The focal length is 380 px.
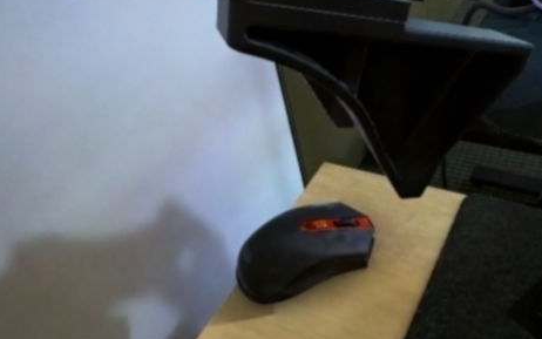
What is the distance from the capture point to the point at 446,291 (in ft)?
0.829

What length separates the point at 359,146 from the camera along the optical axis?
1.409 meters

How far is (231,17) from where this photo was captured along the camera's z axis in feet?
0.308

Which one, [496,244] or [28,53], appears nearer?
[496,244]

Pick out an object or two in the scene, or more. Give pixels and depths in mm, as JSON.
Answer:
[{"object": "black computer mouse", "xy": [339, 234], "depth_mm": 279}]

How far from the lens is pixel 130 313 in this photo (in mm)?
665

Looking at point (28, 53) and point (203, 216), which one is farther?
point (203, 216)

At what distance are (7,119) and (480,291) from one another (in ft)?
1.659

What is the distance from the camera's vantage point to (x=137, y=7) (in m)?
0.562

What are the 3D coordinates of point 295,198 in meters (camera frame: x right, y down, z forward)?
(0.073, 0.086, 1.067)

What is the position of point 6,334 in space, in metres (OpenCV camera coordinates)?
(-0.328, 0.210, 0.507)

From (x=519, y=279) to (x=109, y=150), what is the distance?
0.526 m

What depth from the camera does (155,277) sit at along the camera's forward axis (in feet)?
2.275

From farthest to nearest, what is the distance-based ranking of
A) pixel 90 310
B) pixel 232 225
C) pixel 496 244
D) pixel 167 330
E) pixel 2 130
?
pixel 232 225 > pixel 167 330 > pixel 90 310 > pixel 2 130 > pixel 496 244

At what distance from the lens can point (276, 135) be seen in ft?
3.008

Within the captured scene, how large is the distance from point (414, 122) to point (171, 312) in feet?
2.357

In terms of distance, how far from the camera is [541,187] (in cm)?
112.3

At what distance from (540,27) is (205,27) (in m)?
0.540
